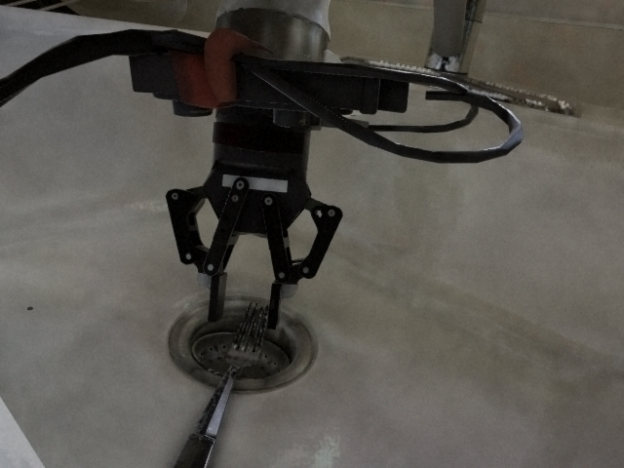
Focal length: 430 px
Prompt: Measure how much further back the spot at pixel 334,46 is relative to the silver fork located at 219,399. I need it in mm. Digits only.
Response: 366

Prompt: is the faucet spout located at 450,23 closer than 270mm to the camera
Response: Nope

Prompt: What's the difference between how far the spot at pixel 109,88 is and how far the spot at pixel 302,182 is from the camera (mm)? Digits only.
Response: 112

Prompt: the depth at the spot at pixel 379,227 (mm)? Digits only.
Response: 455

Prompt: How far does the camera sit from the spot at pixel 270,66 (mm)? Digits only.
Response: 227

